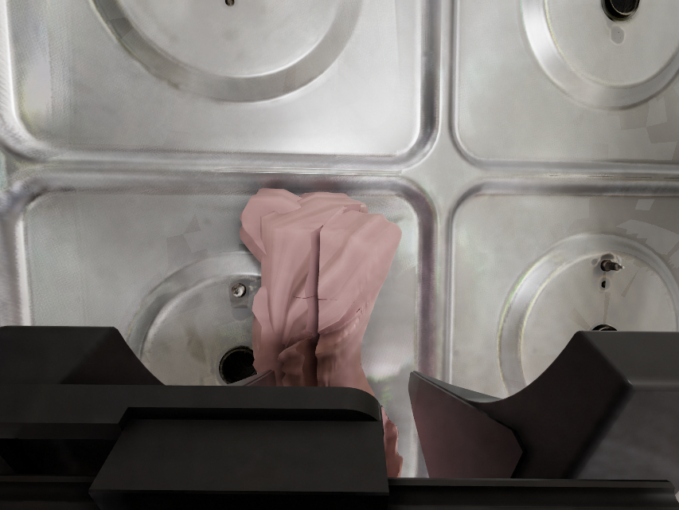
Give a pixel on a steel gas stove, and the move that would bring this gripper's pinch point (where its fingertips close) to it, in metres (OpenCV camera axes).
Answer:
[437, 293], offset (0.060, -0.033, 0.054)

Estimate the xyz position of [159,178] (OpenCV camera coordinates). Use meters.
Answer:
(-0.097, -0.042, 0.185)

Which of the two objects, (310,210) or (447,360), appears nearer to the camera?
(310,210)

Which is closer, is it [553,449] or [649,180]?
[553,449]

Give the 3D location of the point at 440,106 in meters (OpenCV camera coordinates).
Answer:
(0.060, -0.089, 0.203)

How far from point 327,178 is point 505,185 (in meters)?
0.115

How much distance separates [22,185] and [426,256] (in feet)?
0.735

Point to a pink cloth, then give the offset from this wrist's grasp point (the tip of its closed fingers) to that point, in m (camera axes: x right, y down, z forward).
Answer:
[336, 264], offset (-0.003, -0.053, -0.009)

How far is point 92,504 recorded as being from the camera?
3.7 centimetres

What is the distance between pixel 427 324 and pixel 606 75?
203 mm

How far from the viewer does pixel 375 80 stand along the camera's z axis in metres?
0.206

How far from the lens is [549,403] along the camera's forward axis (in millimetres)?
59

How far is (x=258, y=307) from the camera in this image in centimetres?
17.3

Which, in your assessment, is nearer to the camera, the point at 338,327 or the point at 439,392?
the point at 439,392

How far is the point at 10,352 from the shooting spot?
0.047 metres

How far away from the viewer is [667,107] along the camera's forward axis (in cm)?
23.8

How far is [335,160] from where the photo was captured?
7.93 inches

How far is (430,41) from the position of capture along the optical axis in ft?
0.669
